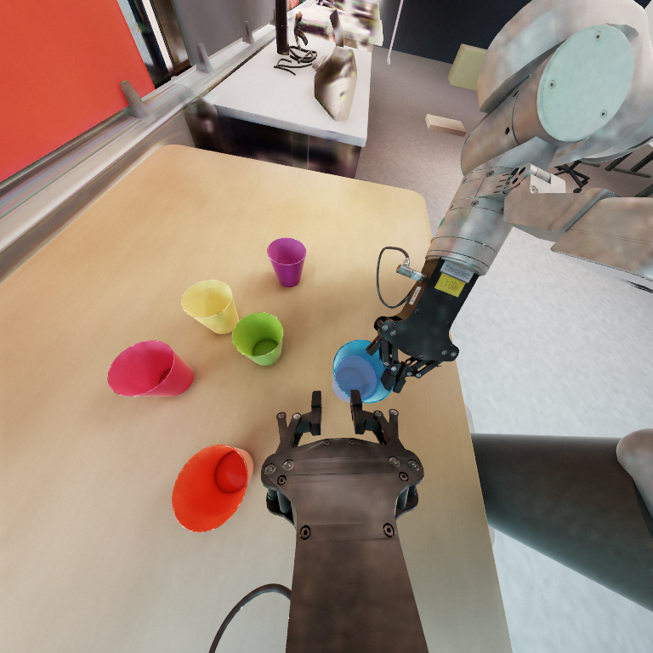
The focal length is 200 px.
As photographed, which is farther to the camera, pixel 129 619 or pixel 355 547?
pixel 129 619

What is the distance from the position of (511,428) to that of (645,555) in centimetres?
118.8

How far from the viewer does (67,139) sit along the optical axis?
0.47 m

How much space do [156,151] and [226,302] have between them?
674mm

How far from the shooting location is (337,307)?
0.43 m

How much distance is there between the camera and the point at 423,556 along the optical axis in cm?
26.3

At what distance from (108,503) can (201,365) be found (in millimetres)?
195

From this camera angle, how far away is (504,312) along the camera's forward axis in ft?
4.76

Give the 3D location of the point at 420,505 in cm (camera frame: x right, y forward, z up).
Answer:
(13.8, 28.8, -26.3)

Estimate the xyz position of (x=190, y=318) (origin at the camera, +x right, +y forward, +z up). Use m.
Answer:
(-0.264, 0.381, 0.016)

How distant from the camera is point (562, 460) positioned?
10.36 inches

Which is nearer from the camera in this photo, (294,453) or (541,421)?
(294,453)

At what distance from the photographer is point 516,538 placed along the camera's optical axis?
1.054ft

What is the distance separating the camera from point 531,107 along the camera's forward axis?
0.13 m

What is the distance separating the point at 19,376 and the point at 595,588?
1.96 meters

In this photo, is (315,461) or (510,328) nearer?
(315,461)

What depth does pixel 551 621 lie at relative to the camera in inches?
29.84

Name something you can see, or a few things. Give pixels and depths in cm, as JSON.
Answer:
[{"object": "red plastic cup", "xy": [215, 477], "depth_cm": 27.4}, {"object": "green plastic cup", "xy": [268, 336], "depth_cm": 36.9}, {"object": "purple plastic cup", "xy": [288, 253], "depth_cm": 42.7}, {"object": "pinkish-red plastic cup", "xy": [124, 375], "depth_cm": 26.7}, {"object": "yellow plastic cup", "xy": [210, 303], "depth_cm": 36.4}]
